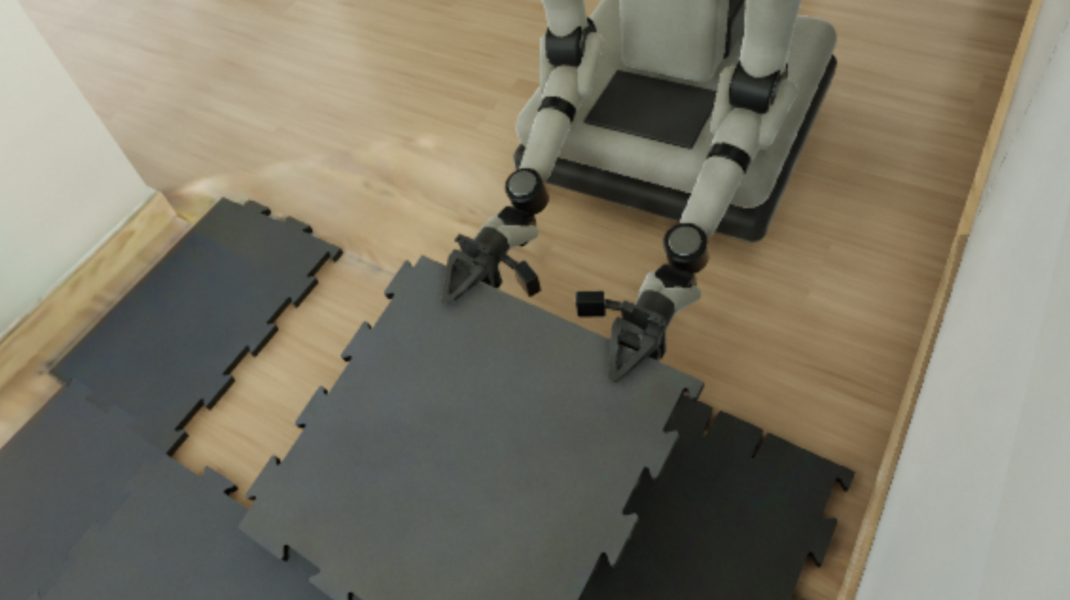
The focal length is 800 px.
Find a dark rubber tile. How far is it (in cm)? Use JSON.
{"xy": [231, 264], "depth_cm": 158.2}
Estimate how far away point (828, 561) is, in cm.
107.6
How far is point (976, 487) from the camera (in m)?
0.498
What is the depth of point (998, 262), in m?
0.787
